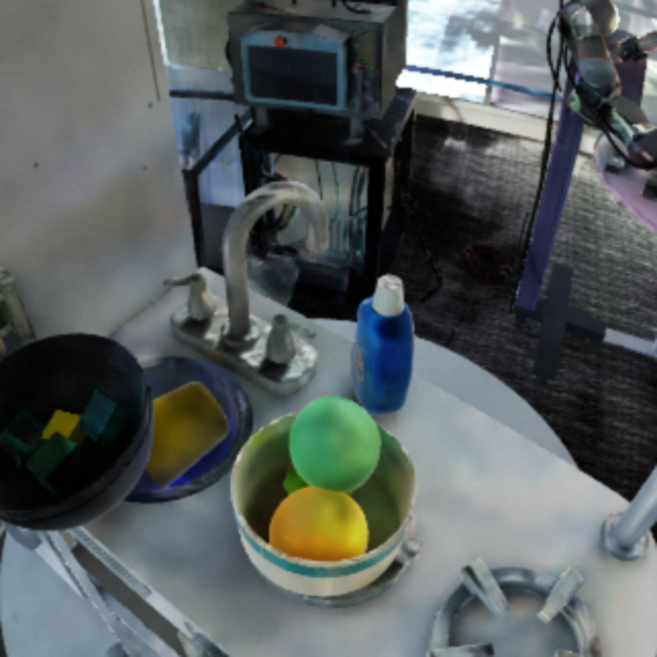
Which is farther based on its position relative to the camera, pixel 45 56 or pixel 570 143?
pixel 570 143

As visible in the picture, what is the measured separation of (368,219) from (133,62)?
154.3cm

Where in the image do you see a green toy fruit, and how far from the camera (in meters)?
(319, 443), 0.397 meters

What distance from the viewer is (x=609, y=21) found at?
1449 mm

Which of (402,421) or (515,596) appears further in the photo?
(402,421)

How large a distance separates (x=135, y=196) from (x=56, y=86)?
0.485ft

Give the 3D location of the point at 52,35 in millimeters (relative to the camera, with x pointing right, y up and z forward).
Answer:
(-200, 236, 441)

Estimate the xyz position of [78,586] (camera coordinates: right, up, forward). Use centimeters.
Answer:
(-33.1, -34.3, 77.3)

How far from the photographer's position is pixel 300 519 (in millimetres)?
387

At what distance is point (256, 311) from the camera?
666 millimetres

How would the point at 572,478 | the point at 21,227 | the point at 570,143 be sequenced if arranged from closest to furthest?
1. the point at 21,227
2. the point at 572,478
3. the point at 570,143

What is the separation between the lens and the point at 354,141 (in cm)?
193.8

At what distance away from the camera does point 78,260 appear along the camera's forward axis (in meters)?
0.561

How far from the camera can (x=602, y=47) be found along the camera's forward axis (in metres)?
1.413

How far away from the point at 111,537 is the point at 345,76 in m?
1.561

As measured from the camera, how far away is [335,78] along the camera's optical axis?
172.5cm

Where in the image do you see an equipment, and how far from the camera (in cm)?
[307,113], 196.2 cm

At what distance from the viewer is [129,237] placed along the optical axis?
60.6 cm

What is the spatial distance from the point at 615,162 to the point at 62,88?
1.839 metres

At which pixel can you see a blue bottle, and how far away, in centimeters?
(384, 368), 52.4 centimeters
